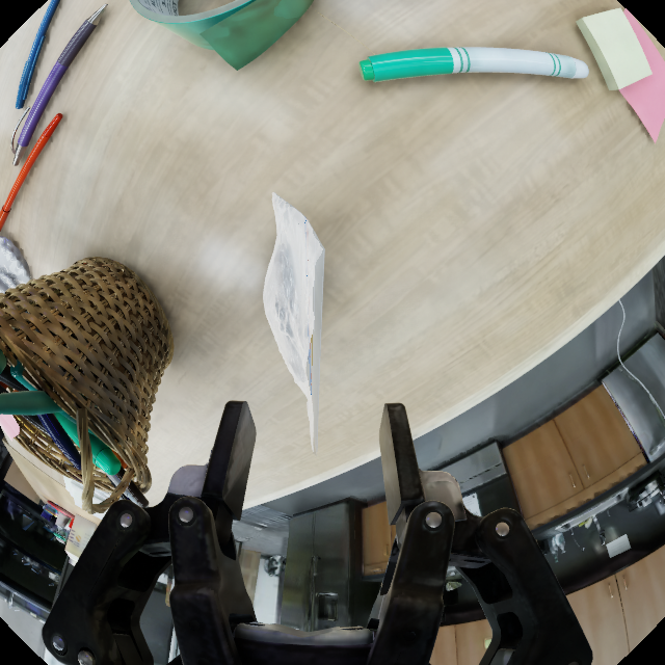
Pixel (469, 289) and the long green pen at (25, 398): which of them is farther from the lens?
Answer: Pixel (469, 289).
The navy pen at (61, 435) and the wicker basket at (94, 288): which of them is farther from the lens?
Answer: The wicker basket.
Pixel (380, 379) and pixel (168, 563): which of them is farther from the lens?
Answer: Pixel (380, 379).
